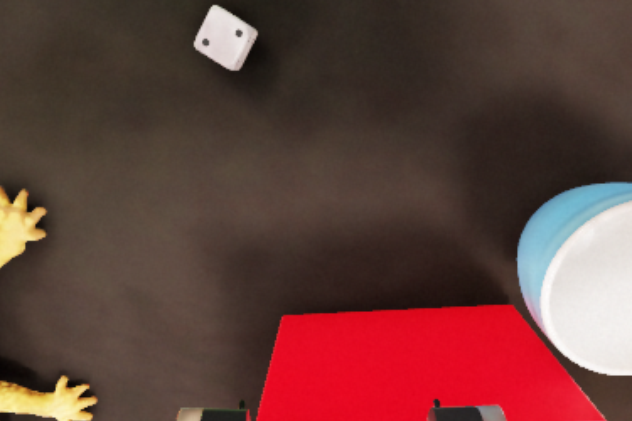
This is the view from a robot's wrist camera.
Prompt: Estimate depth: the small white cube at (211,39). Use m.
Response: 0.175 m

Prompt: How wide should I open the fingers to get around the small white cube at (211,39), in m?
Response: 0.018 m

